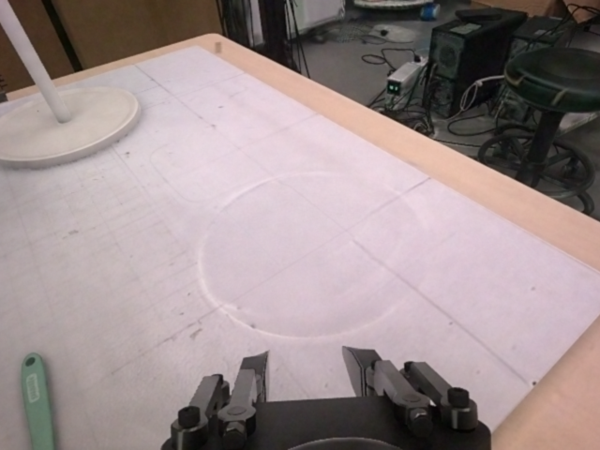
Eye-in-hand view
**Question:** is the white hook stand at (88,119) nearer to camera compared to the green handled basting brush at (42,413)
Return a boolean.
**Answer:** false

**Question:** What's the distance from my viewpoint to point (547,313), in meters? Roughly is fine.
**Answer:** 0.31 m

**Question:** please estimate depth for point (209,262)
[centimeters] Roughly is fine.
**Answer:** 37 cm

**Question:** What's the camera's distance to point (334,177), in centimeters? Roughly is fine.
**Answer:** 45 cm

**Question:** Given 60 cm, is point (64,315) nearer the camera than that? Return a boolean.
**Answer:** true

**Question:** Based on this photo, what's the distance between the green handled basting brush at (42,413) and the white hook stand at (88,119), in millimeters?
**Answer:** 430 mm

